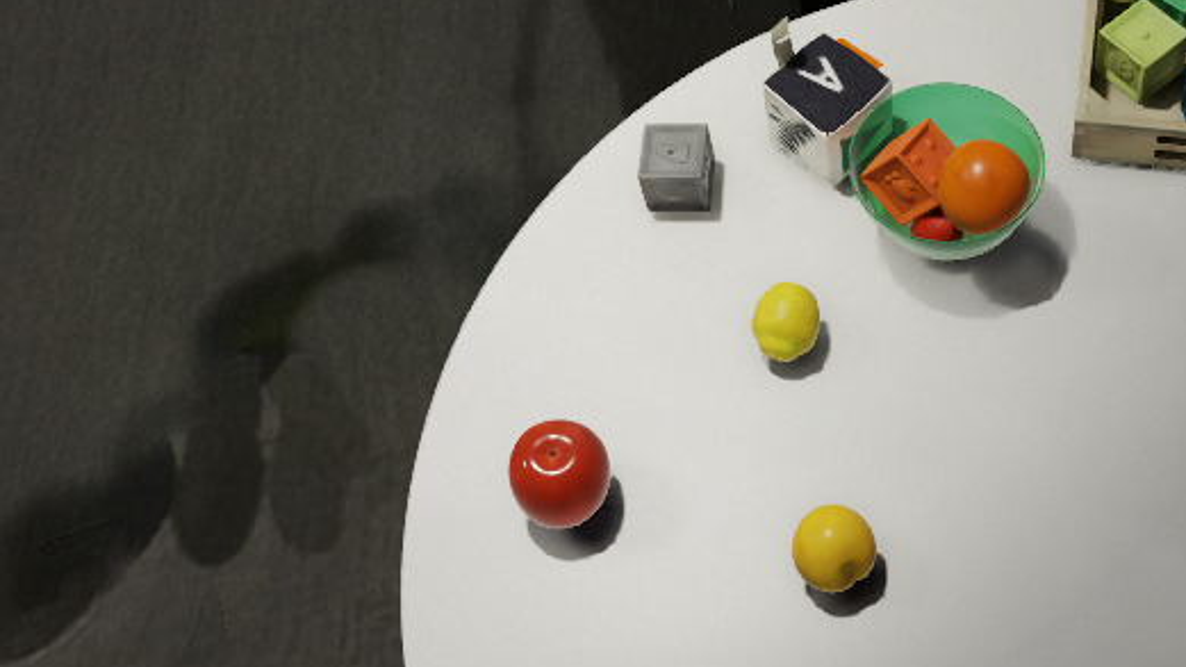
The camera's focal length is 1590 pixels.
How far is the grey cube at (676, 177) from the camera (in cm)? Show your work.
Actual span ≈ 7.6 cm
Edge pixels: (676, 122), (676, 211)
Span in pixels = 211 − 122 = 89 px
Distance = focal length × actual span ÷ span in pixels = 1590 × 7.6 ÷ 89 = 135.8 cm
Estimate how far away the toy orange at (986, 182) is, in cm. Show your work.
Actual span ≈ 7.0 cm
Edge pixels: (949, 220), (1015, 154)
Span in pixels = √((1015 − 949)² + (220 − 154)²) = 93 px
Distance = focal length × actual span ÷ span in pixels = 1590 × 7.0 ÷ 93 = 119.7 cm
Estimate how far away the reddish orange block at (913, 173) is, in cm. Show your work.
Actual span ≈ 7.4 cm
Edge pixels: (881, 202), (951, 141)
Span in pixels = √((951 − 881)² + (202 − 141)²) = 93 px
Distance = focal length × actual span ÷ span in pixels = 1590 × 7.4 ÷ 93 = 126.5 cm
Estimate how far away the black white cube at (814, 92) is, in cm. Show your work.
Actual span ≈ 10.5 cm
Edge pixels: (785, 148), (844, 39)
Span in pixels = √((844 − 785)² + (148 − 39)²) = 124 px
Distance = focal length × actual span ÷ span in pixels = 1590 × 10.5 ÷ 124 = 134.6 cm
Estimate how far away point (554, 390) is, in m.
1.266
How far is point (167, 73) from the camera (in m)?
2.496
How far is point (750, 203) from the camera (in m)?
1.342
